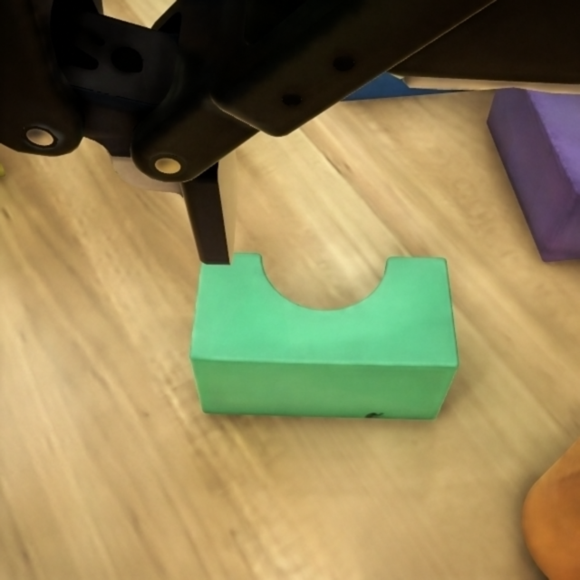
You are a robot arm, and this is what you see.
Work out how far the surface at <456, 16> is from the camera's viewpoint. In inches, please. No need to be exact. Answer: The depth is 3 inches.
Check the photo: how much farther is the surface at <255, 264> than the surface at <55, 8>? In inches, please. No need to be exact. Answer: About 4 inches further away.
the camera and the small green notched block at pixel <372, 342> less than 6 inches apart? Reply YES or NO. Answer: NO
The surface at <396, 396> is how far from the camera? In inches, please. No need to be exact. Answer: The depth is 8 inches.
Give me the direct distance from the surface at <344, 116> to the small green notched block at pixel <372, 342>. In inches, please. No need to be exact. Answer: It's about 5 inches.
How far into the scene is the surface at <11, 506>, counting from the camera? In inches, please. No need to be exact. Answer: 8 inches.
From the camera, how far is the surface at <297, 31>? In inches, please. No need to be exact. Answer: Its depth is about 3 inches.
